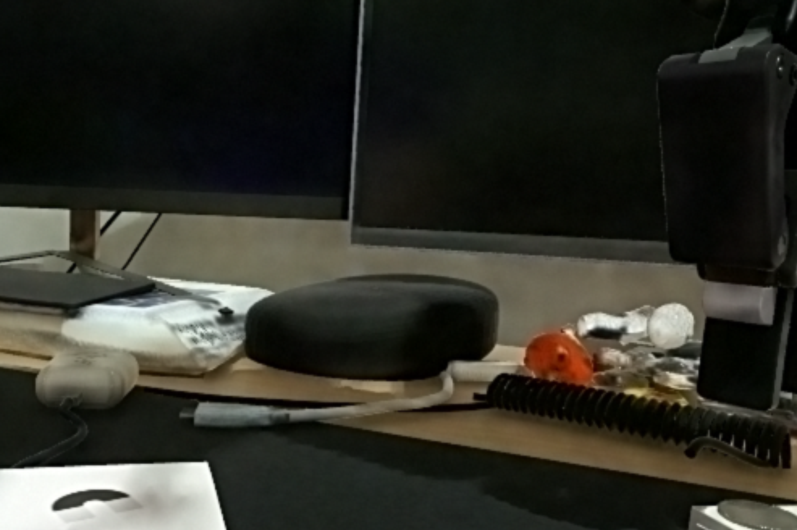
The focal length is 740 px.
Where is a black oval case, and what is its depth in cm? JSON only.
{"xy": [432, 332], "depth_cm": 51.2}
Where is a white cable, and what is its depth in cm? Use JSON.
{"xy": [243, 412], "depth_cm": 37.3}
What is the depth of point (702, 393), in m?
0.236
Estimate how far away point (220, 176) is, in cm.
62.2
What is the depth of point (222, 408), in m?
0.378
